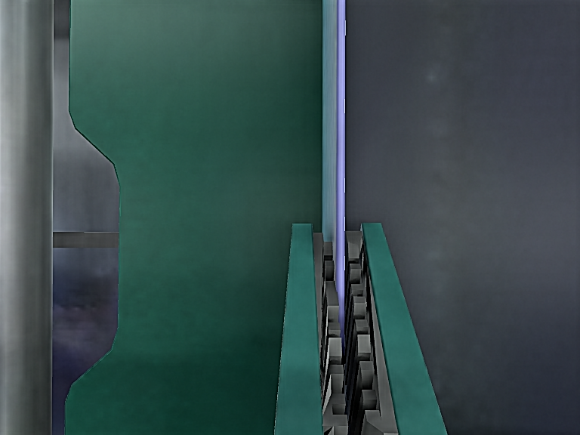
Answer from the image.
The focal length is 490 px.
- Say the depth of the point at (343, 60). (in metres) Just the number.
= 0.087
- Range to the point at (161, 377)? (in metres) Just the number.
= 0.220
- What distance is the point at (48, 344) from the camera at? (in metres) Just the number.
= 0.259
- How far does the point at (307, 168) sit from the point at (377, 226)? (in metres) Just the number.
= 0.123
